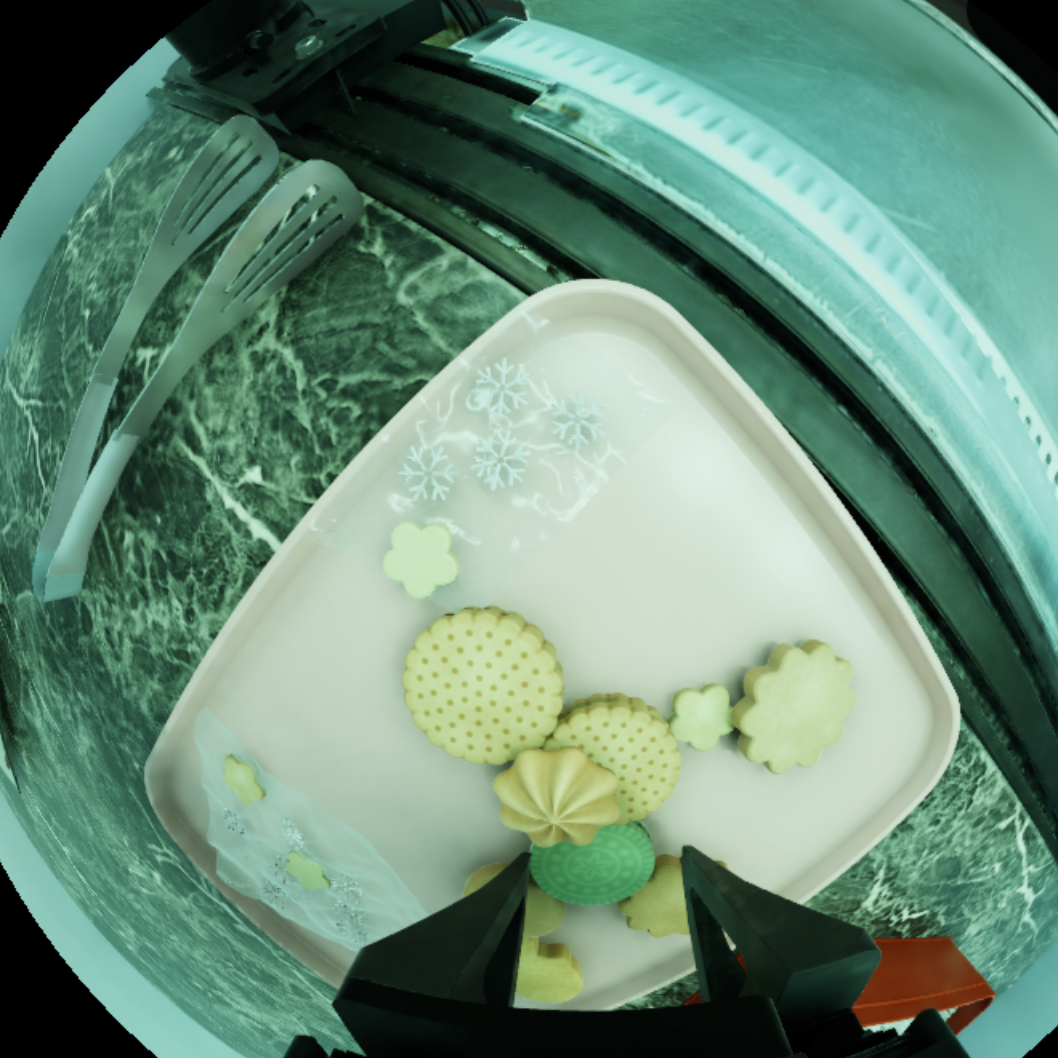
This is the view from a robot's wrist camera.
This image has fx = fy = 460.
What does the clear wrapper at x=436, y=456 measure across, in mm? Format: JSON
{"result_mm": 52}

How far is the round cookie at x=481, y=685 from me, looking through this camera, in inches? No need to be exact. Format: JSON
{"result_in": 5}

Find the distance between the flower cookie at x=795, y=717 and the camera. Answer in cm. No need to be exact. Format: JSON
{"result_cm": 12}

